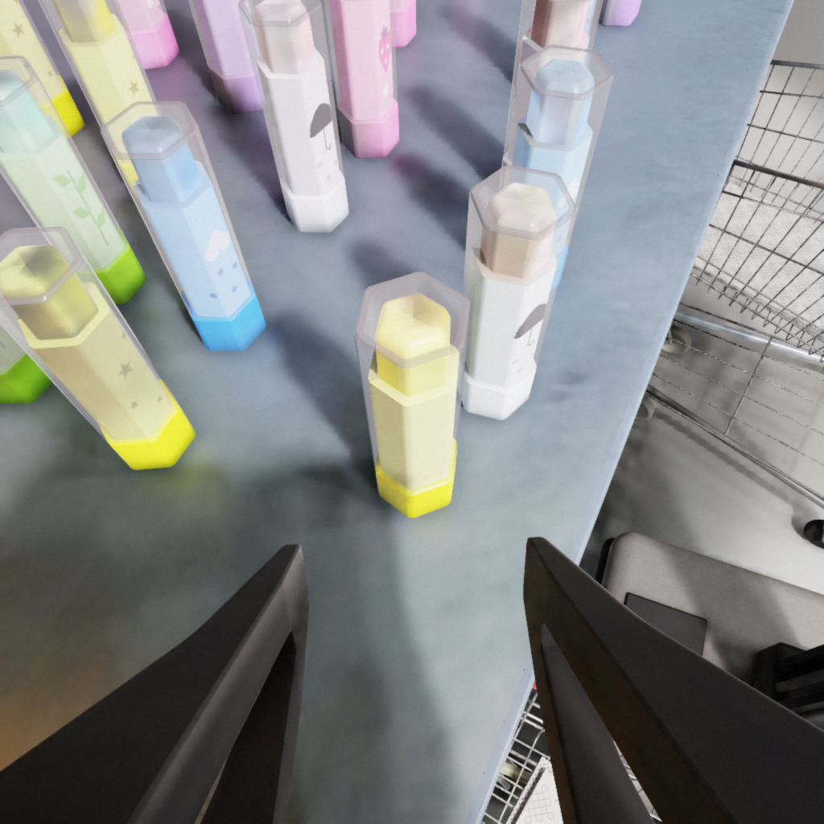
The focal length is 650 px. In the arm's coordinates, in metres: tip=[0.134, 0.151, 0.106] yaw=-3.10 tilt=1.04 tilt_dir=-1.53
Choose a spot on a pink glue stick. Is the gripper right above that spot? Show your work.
Pink glue stick: pixel (368, 101)
Going straight down, the gripper lands at: (417, 635)
Offset right in the picture ≈ -0.010 m
Offset up in the picture ≈ 0.184 m
Picture right, in the arm's axes = (cos(yaw), sin(yaw)) = (cos(-3.10), sin(-3.10)) = (-0.999, -0.042)
Picture up, in the arm's axes = (-sin(yaw), cos(yaw)) = (0.042, -0.999)
Move = offset right * picture right + offset up * picture up = -0.010 * (-0.999, -0.042) + 0.184 * (0.042, -0.999) = (0.018, -0.183) m
Target = tip + move = (0.134, 0.151) + (0.018, -0.183) = (0.152, -0.032) m
Length of the move = sqrt(0.018^2 + (-0.183)^2) = 0.184 m
Lined up (within 0.02 m)? 0.184 >= 0.02, so no
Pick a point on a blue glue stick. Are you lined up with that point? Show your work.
Blue glue stick: pixel (179, 219)
Going straight down, the gripper lands at: (417, 635)
Offset right in the picture ≈ -0.056 m
Offset up in the picture ≈ 0.090 m
Picture right, in the arm's axes = (cos(yaw), sin(yaw)) = (cos(-3.10), sin(-3.10)) = (-0.999, -0.042)
Picture up, in the arm's axes = (-sin(yaw), cos(yaw)) = (0.042, -0.999)
Move = offset right * picture right + offset up * picture up = -0.056 * (-0.999, -0.042) + 0.090 * (0.042, -0.999) = (0.060, -0.088) m
Target = tip + move = (0.134, 0.151) + (0.060, -0.088) = (0.194, 0.063) m
Length of the move = sqrt(0.060^2 + (-0.088)^2) = 0.107 m
Lined up (within 0.02 m)? 0.107 >= 0.02, so no
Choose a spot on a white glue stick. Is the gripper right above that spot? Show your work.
White glue stick: pixel (301, 148)
Going straight down, the gripper lands at: (417, 635)
Offset right in the picture ≈ -0.031 m
Offset up in the picture ≈ 0.143 m
Picture right, in the arm's axes = (cos(yaw), sin(yaw)) = (cos(-3.10), sin(-3.10)) = (-0.999, -0.042)
Picture up, in the arm's axes = (-sin(yaw), cos(yaw)) = (0.042, -0.999)
Move = offset right * picture right + offset up * picture up = -0.031 * (-0.999, -0.042) + 0.143 * (0.042, -0.999) = (0.037, -0.142) m
Target = tip + move = (0.134, 0.151) + (0.037, -0.142) = (0.171, 0.009) m
Length of the move = sqrt(0.037^2 + (-0.142)^2) = 0.147 m
Lined up (within 0.02 m)? 0.147 >= 0.02, so no
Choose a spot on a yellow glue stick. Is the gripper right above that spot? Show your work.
Yellow glue stick: pixel (121, 385)
Going straight down, the gripper lands at: (417, 635)
Offset right in the picture ≈ -0.069 m
Offset up in the picture ≈ 0.052 m
Picture right, in the arm's axes = (cos(yaw), sin(yaw)) = (cos(-3.10), sin(-3.10)) = (-0.999, -0.042)
Picture up, in the arm's axes = (-sin(yaw), cos(yaw)) = (0.042, -0.999)
Move = offset right * picture right + offset up * picture up = -0.069 * (-0.999, -0.042) + 0.052 * (0.042, -0.999) = (0.071, -0.049) m
Target = tip + move = (0.134, 0.151) + (0.071, -0.049) = (0.205, 0.102) m
Length of the move = sqrt(0.071^2 + (-0.049)^2) = 0.086 m
Lined up (within 0.02 m)? 0.086 >= 0.02, so no
